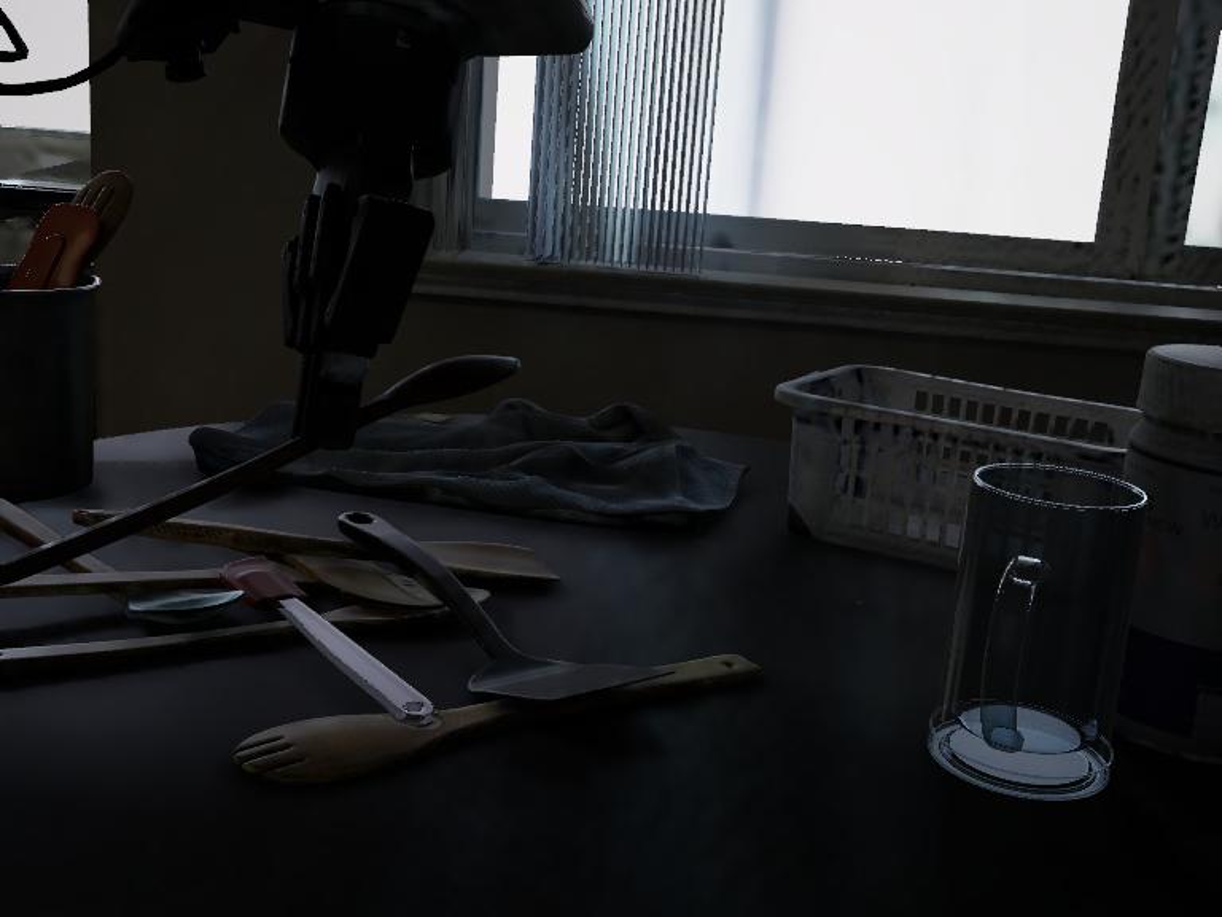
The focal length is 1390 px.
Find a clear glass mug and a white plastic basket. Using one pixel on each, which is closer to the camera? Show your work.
Clear glass mug: at (1030, 583), depth ≈ 62.9 cm
White plastic basket: at (852, 443), depth ≈ 105.2 cm
Depths: 62.9 < 105.2
Closer to the camera: clear glass mug
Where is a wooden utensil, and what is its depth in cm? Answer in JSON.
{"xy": [104, 648], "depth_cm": 75.5}
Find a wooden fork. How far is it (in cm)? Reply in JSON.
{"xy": [382, 741], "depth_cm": 67.6}
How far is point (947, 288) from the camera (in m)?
1.762
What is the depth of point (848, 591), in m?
0.973
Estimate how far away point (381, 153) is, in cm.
56.4
